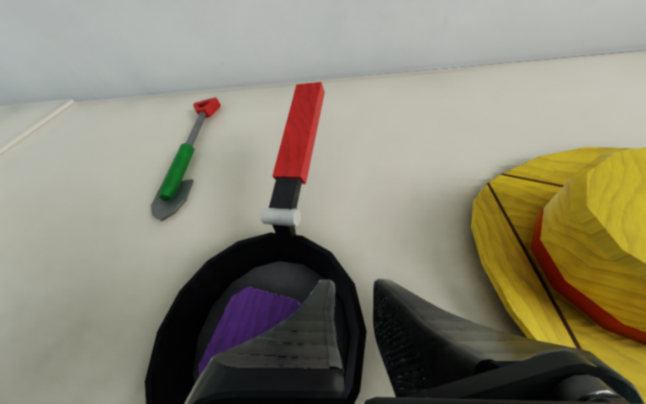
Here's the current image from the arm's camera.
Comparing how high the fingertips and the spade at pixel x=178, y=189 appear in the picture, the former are lower.
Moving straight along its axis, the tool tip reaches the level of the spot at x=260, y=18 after 172 millimetres.
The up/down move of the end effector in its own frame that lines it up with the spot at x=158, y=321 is 35 millimetres down.
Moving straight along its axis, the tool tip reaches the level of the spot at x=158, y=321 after 39 millimetres.
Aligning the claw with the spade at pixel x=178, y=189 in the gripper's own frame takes 143 millimetres to the left and 40 millimetres up.
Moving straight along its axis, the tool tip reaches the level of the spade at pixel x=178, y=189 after 116 millimetres.
